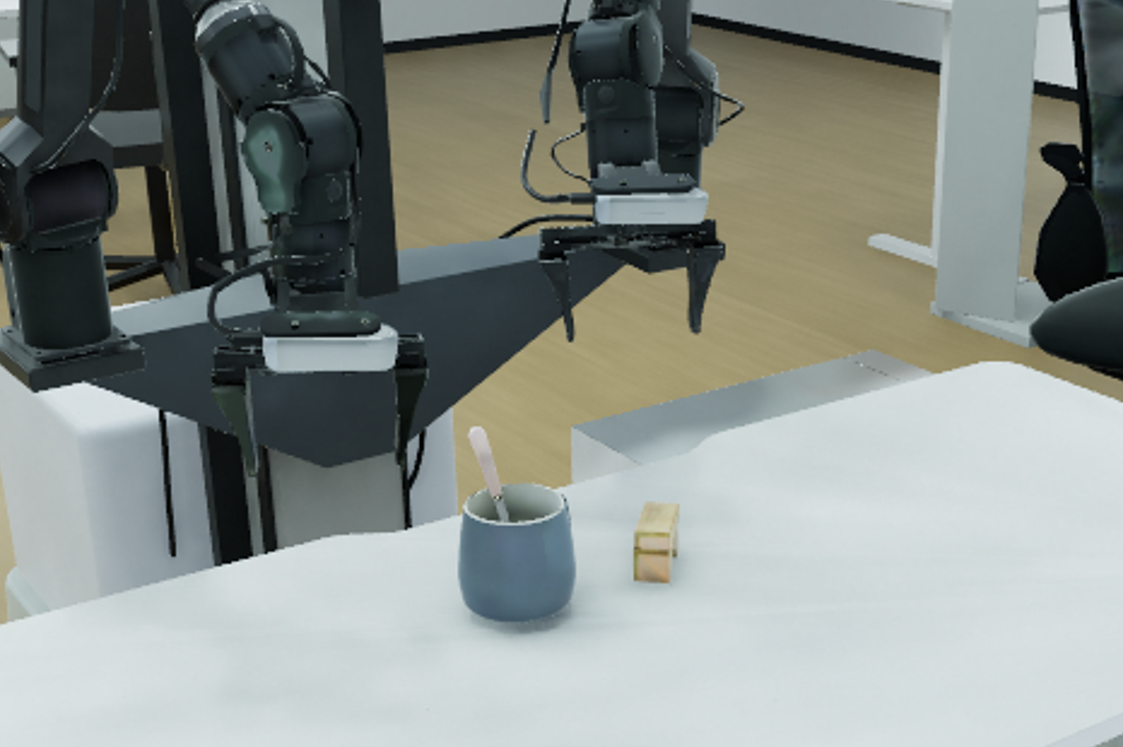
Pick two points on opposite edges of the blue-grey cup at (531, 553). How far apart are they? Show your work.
True span ≈ 8.9 cm
Opposite edges: (457, 553), (572, 553)
Apparent span = 572 - 457 = 115 px
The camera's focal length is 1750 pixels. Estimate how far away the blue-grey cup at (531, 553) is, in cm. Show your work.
Distance = focal length * true span / apparent span = 1750 * 8.9 / 115 = 135.4 cm
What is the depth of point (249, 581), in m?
1.434
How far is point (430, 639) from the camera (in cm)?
133.9
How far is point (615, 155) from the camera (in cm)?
140.5
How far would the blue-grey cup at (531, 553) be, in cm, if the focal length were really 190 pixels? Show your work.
Distance = focal length * true span / apparent span = 190 * 8.9 / 115 = 14.7 cm
